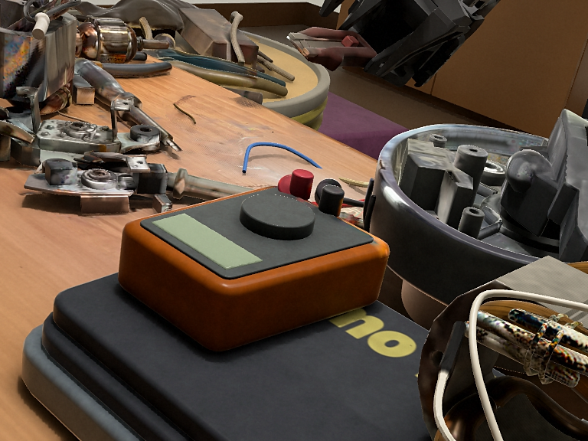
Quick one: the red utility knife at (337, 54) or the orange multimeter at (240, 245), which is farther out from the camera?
The red utility knife.

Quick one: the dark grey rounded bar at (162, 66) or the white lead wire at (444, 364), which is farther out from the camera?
The dark grey rounded bar.

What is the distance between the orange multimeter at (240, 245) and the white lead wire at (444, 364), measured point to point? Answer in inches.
About 4.0 in.

